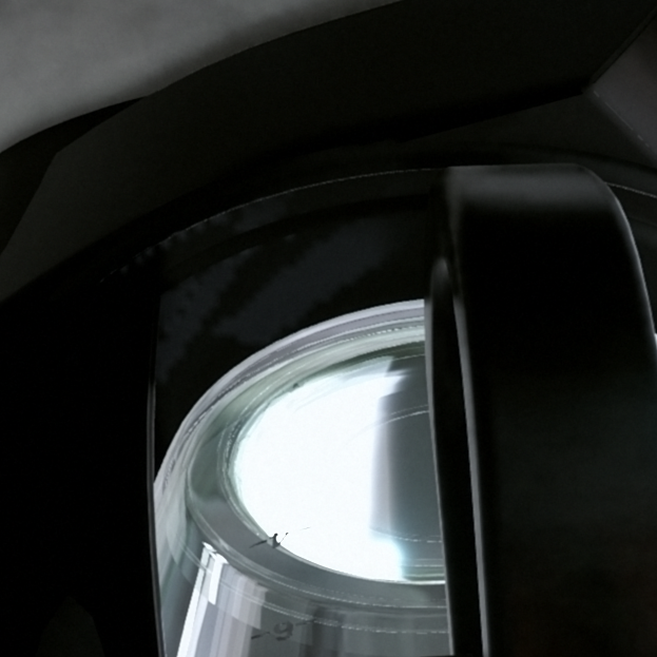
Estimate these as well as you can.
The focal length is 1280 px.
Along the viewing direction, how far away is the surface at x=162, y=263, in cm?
It's about 24.4 cm away.
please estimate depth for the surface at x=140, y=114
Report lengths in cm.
Roughly 25.6 cm.
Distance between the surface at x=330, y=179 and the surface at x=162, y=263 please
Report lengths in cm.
Roughly 3.9 cm.
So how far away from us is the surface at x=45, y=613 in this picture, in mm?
The camera is 208 mm from the surface at x=45, y=613.
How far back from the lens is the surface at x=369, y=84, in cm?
That's 23.1 cm.
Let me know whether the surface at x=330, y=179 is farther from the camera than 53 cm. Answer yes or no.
No.
